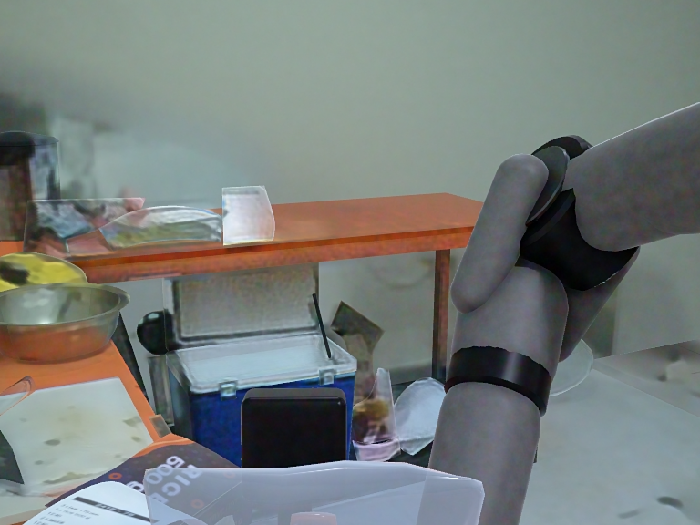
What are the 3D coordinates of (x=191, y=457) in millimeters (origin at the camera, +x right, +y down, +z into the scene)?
(-165, 203, 836)

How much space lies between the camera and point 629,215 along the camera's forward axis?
45.6 centimetres

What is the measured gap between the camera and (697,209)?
41.2cm

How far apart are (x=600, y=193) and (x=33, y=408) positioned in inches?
34.70

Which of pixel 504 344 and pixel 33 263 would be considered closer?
pixel 504 344

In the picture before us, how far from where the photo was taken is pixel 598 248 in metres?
0.496

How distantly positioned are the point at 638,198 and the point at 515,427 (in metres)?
0.147

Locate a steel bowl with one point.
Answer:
[89, 313]

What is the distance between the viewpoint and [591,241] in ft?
1.609

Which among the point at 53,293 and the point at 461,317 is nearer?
the point at 461,317

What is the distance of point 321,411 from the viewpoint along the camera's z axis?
0.314 m

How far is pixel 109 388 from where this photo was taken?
1158 mm

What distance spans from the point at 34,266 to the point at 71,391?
60.0 cm

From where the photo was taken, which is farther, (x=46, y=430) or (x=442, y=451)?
(x=46, y=430)

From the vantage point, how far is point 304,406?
31.4 cm

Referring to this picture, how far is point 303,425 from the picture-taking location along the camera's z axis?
0.314 meters

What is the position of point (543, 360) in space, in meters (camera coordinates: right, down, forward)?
(0.117, 0.059, 0.485)

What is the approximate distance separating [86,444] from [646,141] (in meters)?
0.789
